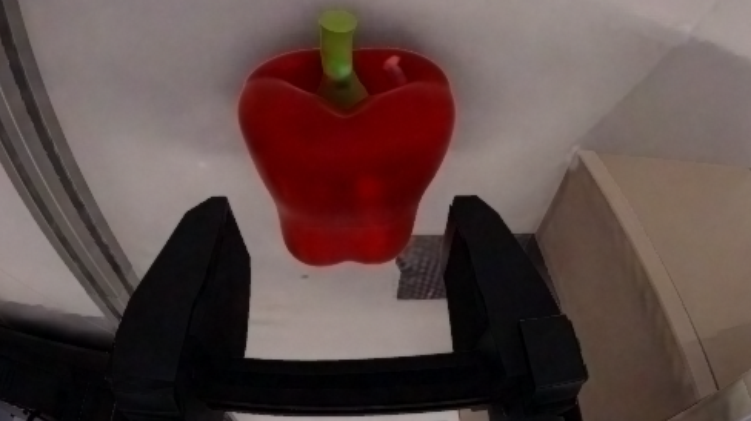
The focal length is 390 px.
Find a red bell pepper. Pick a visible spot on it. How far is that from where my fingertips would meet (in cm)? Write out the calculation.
Where the fingertips would meet: at (345, 238), depth ≈ 9.9 cm
Red bell pepper: at (363, 112), depth ≈ 7.7 cm
Ahead = object depth − fingertip depth = 7.7 − 9.9 = -2.2 cm
Right of the fingertips ≈ 0.4 cm
Down from the fingertips ≈ -2.8 cm
Total distance = √(ahead² + right² + down²) = √((-2.2)² + 0.4² + (-2.8)²) = 3.6 cm
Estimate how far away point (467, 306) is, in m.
0.076
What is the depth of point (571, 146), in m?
0.124
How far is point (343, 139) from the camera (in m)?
0.073
